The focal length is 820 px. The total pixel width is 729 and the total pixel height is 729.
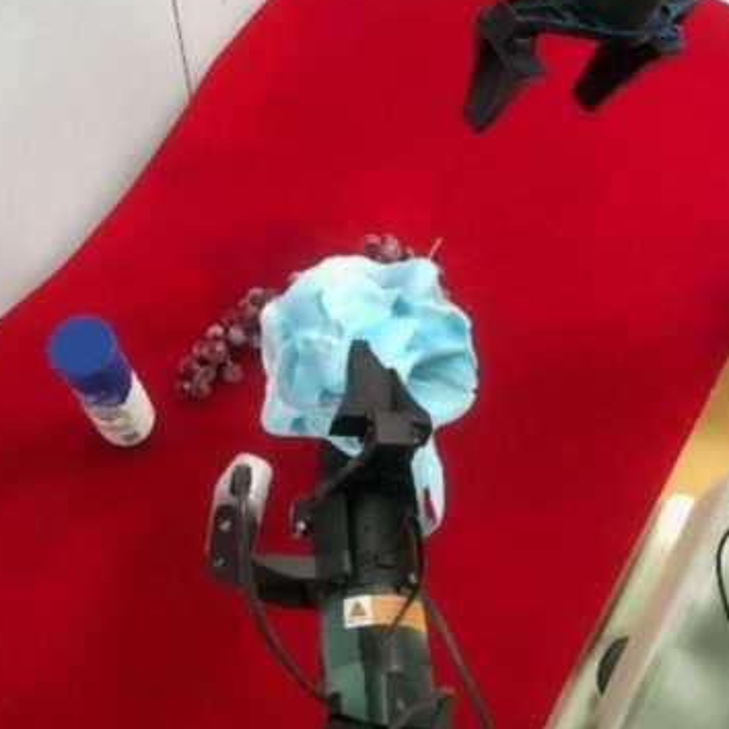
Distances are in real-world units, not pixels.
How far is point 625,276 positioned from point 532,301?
0.10 metres

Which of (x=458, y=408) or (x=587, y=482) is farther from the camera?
(x=587, y=482)

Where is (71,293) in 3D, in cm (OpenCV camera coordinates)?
(-28.2, -6.8, 76.4)

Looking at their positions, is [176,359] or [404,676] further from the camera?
[176,359]

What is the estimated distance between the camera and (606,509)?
72.6cm

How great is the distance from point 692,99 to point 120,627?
78.1 cm

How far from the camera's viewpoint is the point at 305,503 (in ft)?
1.53

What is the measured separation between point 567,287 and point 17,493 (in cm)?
54.4

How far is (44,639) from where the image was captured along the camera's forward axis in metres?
0.65

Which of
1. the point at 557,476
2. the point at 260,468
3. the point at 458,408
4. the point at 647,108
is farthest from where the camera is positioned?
the point at 647,108

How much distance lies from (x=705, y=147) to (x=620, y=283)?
19.4 centimetres

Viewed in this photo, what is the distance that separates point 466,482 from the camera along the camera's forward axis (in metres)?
0.72

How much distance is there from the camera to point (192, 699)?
25.20 inches

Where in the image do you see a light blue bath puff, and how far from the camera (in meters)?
(421,311), 0.512 meters

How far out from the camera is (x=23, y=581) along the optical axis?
662 mm

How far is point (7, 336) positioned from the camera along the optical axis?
29.23 inches

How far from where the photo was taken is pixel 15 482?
2.271ft

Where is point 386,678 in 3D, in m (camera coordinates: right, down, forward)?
(0.010, 0.153, 0.399)
